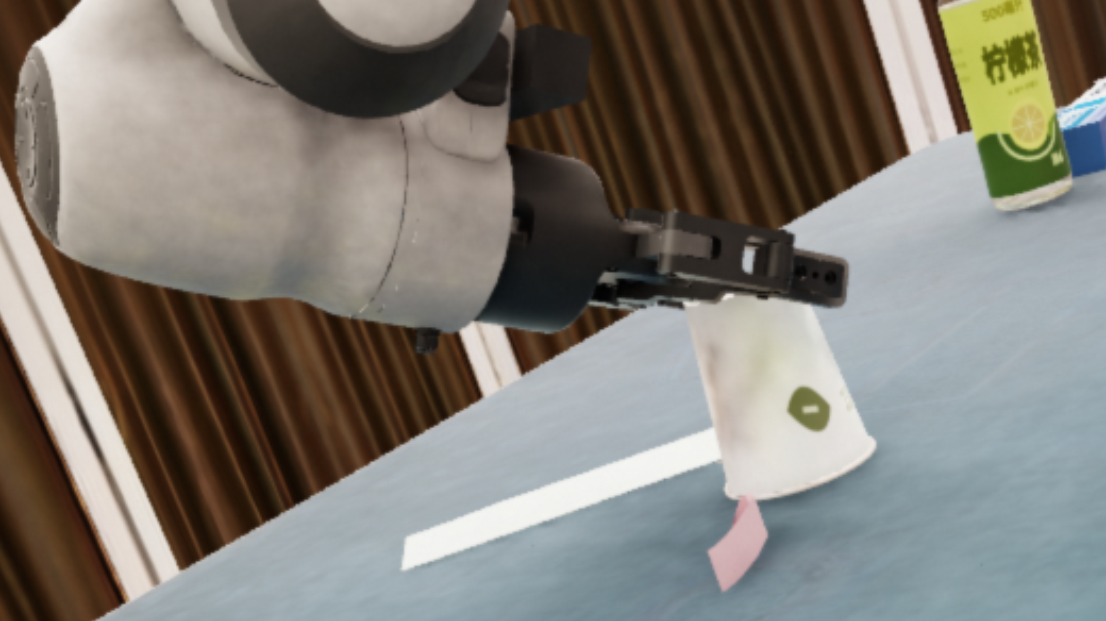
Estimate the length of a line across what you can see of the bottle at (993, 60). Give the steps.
Real size ≈ 6.1 cm
Edge pixels: (955, 71), (1042, 48)
Size in the image = √((1042 − 955)² + (71 − 48)²) = 90 px
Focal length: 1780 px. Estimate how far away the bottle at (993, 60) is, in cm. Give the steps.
Distance = focal length × real size / size in the image = 1780 × 6.1 / 90 = 120.6 cm
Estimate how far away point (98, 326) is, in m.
1.549
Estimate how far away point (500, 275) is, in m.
0.713
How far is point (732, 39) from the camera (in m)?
1.991
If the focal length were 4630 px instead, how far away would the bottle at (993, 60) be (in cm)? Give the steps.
Distance = focal length × real size / size in the image = 4630 × 6.1 / 90 = 313.8 cm
